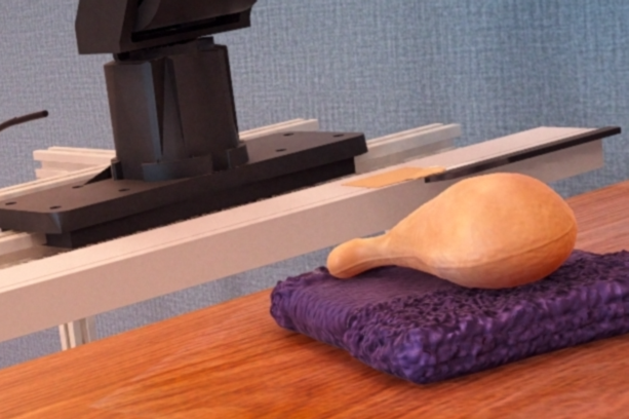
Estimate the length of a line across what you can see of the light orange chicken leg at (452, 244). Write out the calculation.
True span ~ 3.2 cm
Edges: (452, 184), (452, 282)
Span in the image = 282 - 184 = 98 px
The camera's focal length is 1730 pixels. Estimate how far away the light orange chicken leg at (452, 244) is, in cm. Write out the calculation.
Distance from the camera = focal length * true span / span in the image = 1730 * 3.2 / 98 = 56.5 cm
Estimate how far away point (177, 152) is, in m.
0.842
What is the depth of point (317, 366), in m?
0.550
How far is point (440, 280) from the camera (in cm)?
56.8
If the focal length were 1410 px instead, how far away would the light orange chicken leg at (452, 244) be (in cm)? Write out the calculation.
Distance from the camera = focal length * true span / span in the image = 1410 * 3.2 / 98 = 46.0 cm
